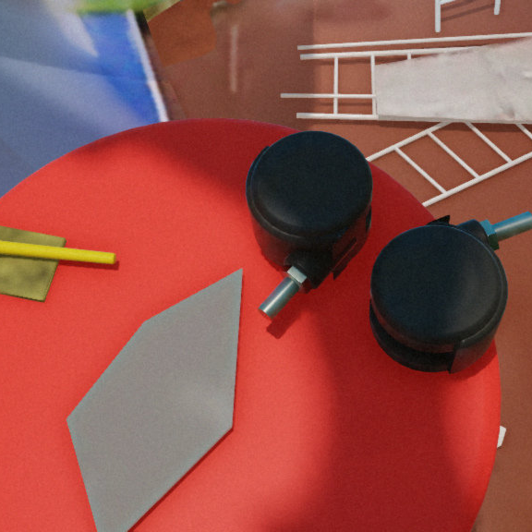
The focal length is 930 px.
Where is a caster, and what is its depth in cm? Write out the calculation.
Position in the image: (298, 196)
Edge pixels: (303, 131), (319, 285)
Size in the image = sqrt((319 - 303)^2 + (285 - 131)^2) = 155 px
Physical size ≈ 6.4 cm
Depth = focal length * physical size / size in the image = 930 * 6.4 / 155 = 38.4 cm
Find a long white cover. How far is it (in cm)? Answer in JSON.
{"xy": [465, 81], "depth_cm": 94.0}
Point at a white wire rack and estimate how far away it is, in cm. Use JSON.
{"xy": [392, 148], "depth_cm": 94.2}
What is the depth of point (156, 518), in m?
0.366
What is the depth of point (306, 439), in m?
0.374
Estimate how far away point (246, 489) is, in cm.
36.8
